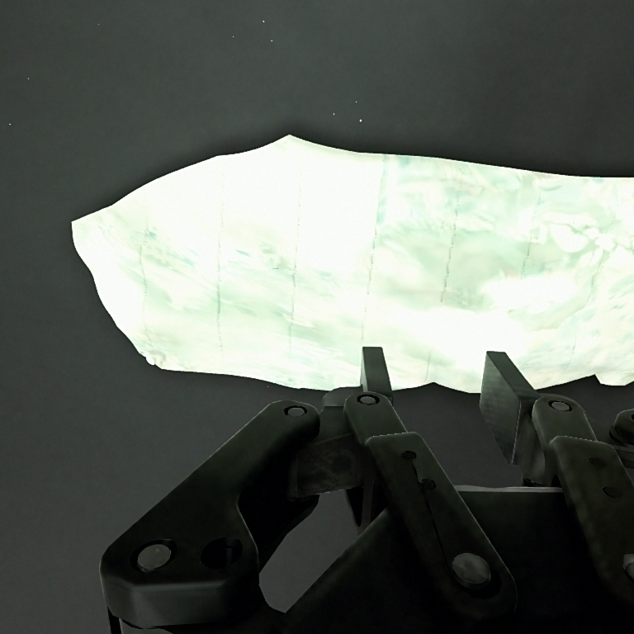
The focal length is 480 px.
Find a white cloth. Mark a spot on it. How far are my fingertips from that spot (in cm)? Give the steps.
Where the fingertips would meet: at (430, 373), depth ≈ 17.0 cm
White cloth: at (297, 205), depth ≈ 22.5 cm
Ahead = object depth − fingertip depth = 22.5 − 17.0 = 5.5 cm
Right of the fingertips ≈ -5.3 cm
Down from the fingertips ≈ -7.1 cm
Straight-line distance = √(ahead² + right² + down²) = √(5.5² + (-5.3)² + (-7.1)²) = 10.4 cm
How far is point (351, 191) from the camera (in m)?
0.223
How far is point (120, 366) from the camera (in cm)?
27.6
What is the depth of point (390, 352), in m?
0.253
